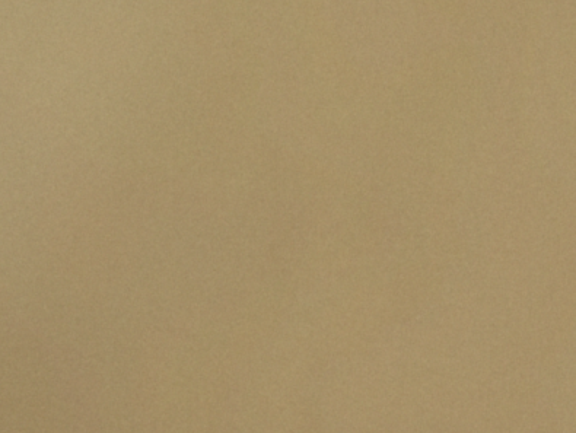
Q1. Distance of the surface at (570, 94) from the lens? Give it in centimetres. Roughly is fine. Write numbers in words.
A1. thirteen centimetres

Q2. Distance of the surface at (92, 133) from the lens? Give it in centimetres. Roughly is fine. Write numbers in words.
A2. ten centimetres

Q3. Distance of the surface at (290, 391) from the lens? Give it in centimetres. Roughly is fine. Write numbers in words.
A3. ten centimetres

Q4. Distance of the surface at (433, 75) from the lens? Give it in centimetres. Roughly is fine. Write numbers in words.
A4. twelve centimetres

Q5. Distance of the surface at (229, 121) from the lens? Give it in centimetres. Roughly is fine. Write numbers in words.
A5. ten centimetres

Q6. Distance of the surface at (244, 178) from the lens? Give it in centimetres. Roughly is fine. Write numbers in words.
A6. ten centimetres

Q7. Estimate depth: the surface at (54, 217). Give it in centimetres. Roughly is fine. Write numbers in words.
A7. nine centimetres

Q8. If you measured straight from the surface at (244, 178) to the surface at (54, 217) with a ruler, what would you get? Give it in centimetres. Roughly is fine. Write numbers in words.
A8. two centimetres

